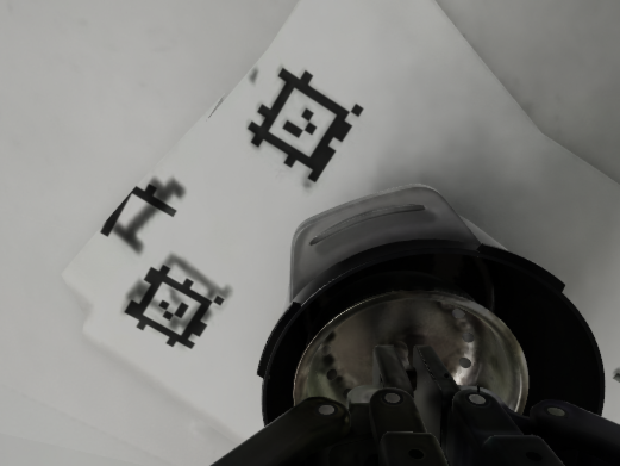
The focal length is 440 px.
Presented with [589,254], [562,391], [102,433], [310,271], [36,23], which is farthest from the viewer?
[102,433]

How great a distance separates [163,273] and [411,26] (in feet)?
0.528

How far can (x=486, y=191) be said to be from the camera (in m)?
0.203

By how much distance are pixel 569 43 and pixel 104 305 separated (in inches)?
9.76

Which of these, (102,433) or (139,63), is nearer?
(139,63)

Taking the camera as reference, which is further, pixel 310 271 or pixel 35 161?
pixel 35 161

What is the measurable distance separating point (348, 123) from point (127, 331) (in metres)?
0.154

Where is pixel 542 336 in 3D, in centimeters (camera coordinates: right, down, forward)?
(9.4, 4.2, 18.1)

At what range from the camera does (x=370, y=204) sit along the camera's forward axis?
132 millimetres

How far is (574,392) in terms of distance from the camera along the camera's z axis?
0.525ft

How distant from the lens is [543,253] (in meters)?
0.212

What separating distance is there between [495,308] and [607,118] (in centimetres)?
9.9

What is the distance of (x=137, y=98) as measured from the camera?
0.644 feet

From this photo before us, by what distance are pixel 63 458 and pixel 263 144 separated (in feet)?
0.719

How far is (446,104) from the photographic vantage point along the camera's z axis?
19.1cm

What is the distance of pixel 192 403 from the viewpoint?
0.246m

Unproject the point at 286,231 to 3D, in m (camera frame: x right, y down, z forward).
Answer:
(-0.011, -0.001, 0.213)

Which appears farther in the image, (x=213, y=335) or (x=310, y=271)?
(x=213, y=335)

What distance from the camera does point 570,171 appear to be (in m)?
0.199

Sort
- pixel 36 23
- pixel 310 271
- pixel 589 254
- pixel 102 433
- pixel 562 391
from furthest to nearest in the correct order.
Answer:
pixel 102 433 > pixel 589 254 > pixel 36 23 > pixel 562 391 > pixel 310 271

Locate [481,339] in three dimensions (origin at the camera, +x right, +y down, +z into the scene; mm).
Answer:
(65, 40, 171)

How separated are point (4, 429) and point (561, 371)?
11.39 inches

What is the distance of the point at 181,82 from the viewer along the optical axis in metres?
0.193
